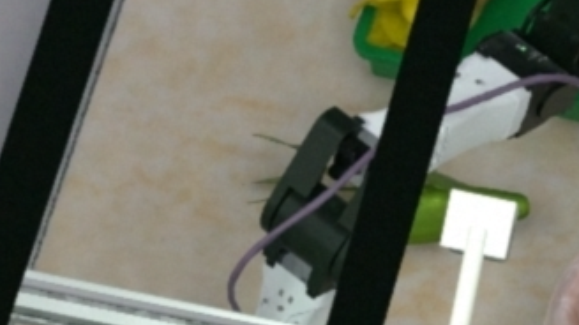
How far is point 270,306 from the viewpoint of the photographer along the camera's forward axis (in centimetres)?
416.5

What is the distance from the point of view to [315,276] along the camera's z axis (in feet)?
13.515

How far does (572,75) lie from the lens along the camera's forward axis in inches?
168.52

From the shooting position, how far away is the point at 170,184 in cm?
456.4

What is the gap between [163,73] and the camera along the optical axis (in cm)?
462.5

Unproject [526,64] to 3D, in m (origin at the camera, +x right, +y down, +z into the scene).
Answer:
(0.203, -0.084, 4.248)

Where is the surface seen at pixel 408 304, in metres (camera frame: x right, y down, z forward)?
(0.107, 0.128, 4.486)

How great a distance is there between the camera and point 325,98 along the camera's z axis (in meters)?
4.600

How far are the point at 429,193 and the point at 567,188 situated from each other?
0.458 ft

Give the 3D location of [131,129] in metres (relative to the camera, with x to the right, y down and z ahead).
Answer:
(-0.146, -0.030, 4.596)

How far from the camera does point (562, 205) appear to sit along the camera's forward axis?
4.526 metres

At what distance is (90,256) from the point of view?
4.532 metres

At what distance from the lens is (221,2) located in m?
4.659
